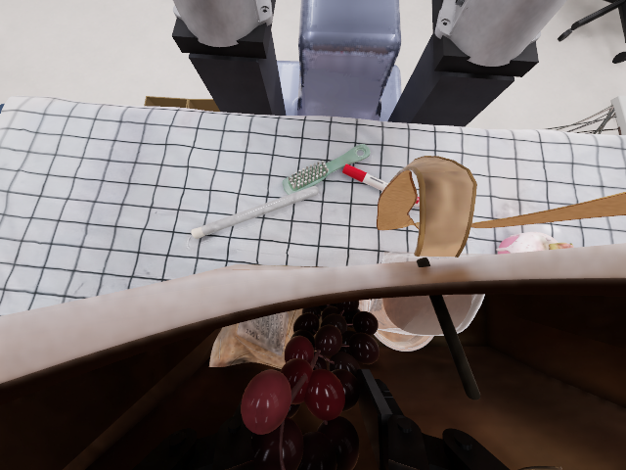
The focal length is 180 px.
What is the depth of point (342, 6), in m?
0.36
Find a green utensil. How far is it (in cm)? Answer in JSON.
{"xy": [349, 158], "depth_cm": 31.8}
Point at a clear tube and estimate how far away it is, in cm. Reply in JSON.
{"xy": [214, 226], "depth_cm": 28.6}
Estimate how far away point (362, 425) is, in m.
0.14
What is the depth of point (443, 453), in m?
0.07
